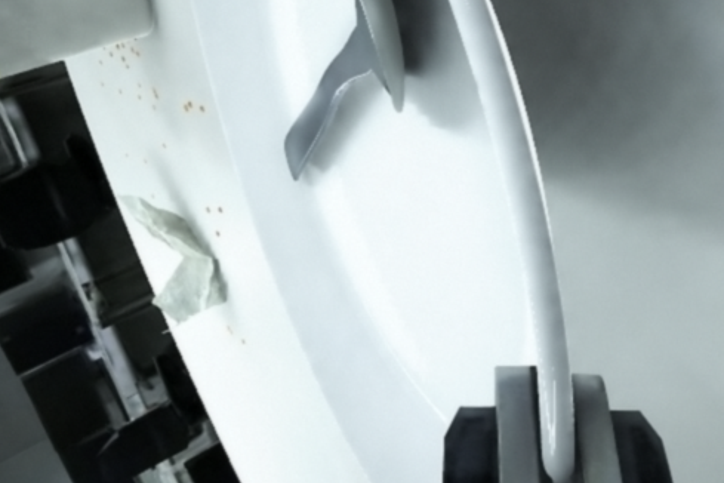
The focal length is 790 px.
The white mug near (95, 0) vs. the silver spoon — which is nearer the gripper?
(1) the white mug
(2) the silver spoon
Answer: (2) the silver spoon
